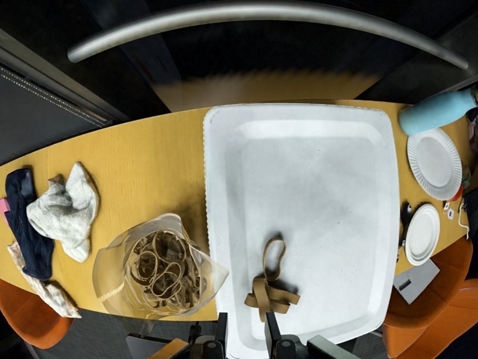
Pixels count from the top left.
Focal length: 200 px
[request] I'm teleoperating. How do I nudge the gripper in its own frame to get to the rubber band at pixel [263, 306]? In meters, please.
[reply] You'd move 0.021 m right, 0.020 m down and 0.058 m forward.
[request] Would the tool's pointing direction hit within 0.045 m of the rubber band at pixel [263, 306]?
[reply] Yes.
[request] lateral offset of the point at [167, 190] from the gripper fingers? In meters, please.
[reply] 0.147 m left.
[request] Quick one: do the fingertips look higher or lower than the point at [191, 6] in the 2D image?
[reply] The fingertips are lower in the 2D image.
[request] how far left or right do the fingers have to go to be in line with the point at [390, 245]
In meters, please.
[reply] 0.212 m right, more or less.
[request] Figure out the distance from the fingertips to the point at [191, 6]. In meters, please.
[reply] Close to 0.379 m.
